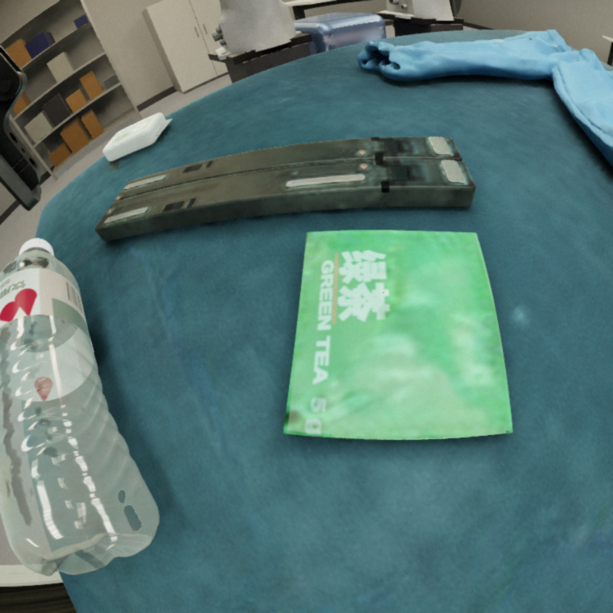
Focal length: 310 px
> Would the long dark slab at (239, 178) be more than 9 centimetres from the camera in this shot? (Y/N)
Y.
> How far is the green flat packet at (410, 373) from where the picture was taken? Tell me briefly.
About 10.7 centimetres from the camera.
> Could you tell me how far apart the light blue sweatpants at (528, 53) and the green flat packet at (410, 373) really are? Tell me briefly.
I'd say 58.1 centimetres.
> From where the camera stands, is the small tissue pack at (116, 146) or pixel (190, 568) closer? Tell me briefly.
Pixel (190, 568) sits closer.
